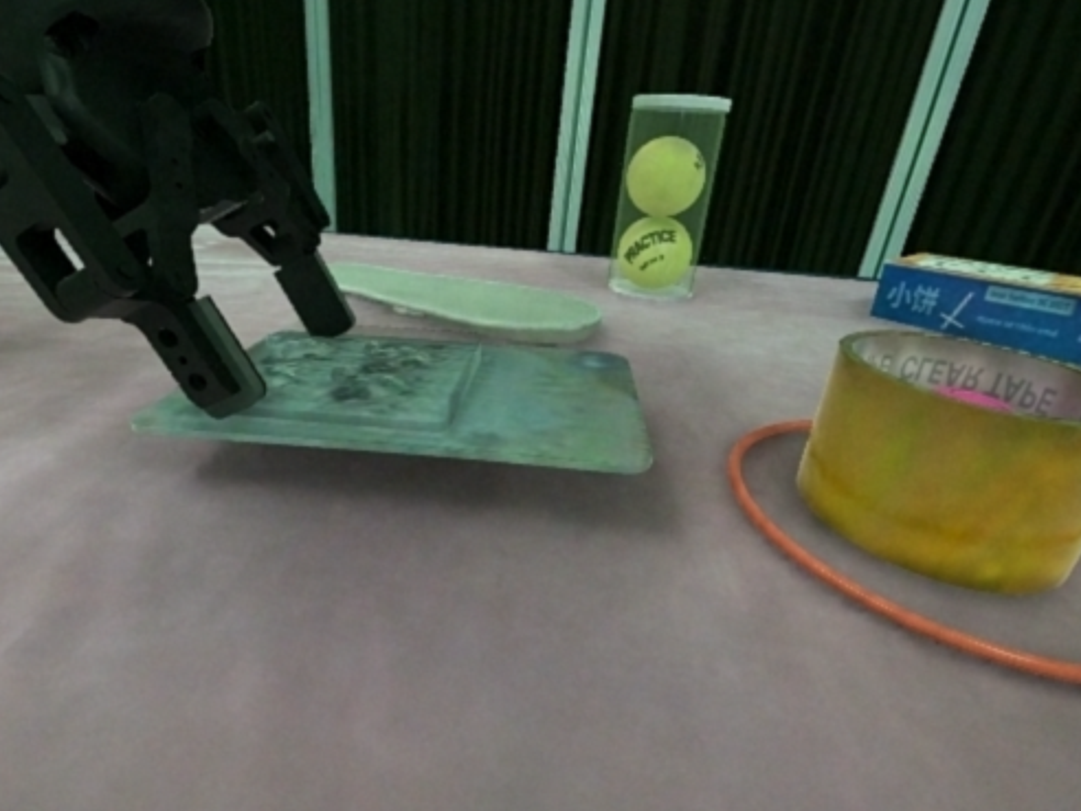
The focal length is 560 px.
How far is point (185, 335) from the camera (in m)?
0.172
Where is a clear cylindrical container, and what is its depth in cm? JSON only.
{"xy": [682, 170], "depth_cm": 45.0}
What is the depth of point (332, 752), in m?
0.121
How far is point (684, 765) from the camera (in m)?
0.122
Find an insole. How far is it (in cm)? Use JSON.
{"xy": [460, 310], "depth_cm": 39.5}
